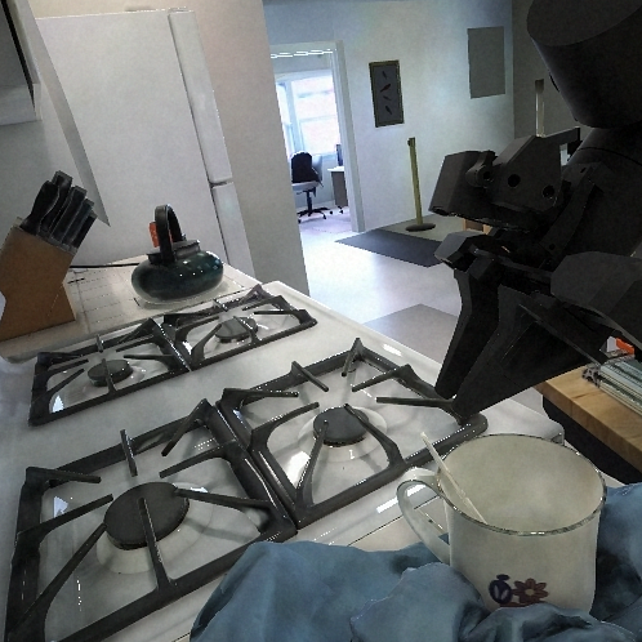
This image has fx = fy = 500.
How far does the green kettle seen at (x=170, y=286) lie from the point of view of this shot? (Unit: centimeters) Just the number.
106.1
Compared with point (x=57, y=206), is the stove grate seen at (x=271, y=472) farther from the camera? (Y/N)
N
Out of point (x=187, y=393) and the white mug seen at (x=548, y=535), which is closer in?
white mug seen at (x=548, y=535)
